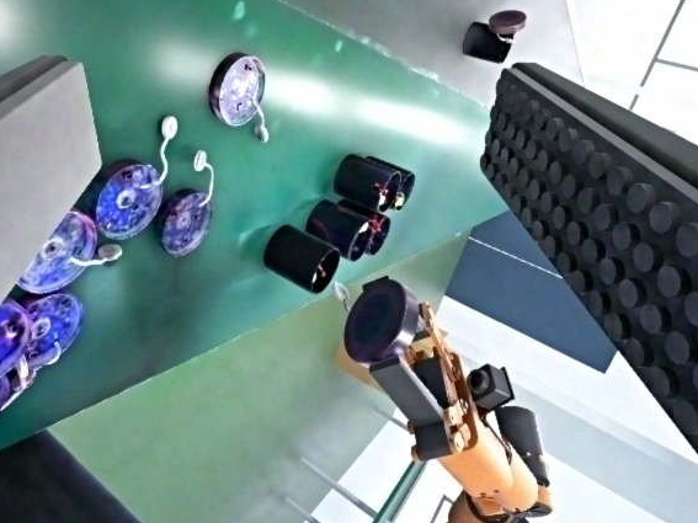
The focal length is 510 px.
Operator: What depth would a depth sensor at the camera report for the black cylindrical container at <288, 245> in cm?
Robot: 59.1 cm
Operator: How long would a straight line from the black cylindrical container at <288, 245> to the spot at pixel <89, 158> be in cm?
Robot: 50.6 cm
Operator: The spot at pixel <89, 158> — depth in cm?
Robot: 8.6 cm
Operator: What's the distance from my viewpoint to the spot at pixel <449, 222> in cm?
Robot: 147.4 cm
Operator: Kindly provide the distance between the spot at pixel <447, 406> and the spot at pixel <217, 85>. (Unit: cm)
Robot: 30.4 cm
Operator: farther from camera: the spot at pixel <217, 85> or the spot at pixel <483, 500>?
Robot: the spot at pixel <483, 500>
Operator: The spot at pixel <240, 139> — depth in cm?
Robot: 46.4 cm
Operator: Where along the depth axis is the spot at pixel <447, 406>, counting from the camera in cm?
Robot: 39.8 cm
